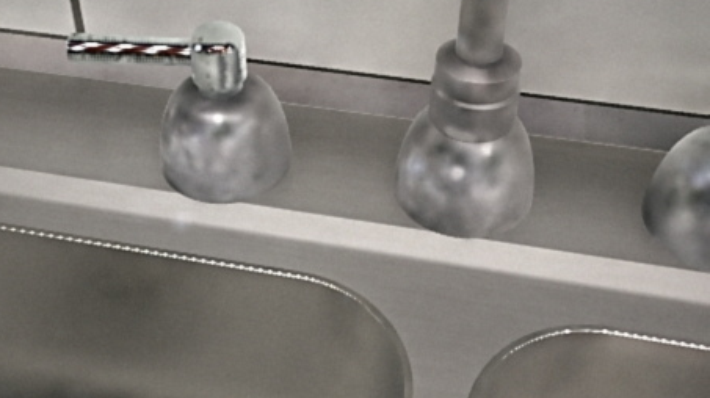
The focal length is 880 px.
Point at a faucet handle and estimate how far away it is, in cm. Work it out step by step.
Pixel: (224, 79)
Edge pixels: (67, 59), (245, 59)
Span in the image = 245 - 67 = 178 px
Physical span ≈ 7.1 cm
Distance = focal length · physical span / span in the image = 880 · 7.1 / 178 = 35.1 cm
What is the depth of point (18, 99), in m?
0.423
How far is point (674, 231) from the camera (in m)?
0.333
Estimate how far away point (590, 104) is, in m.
0.421
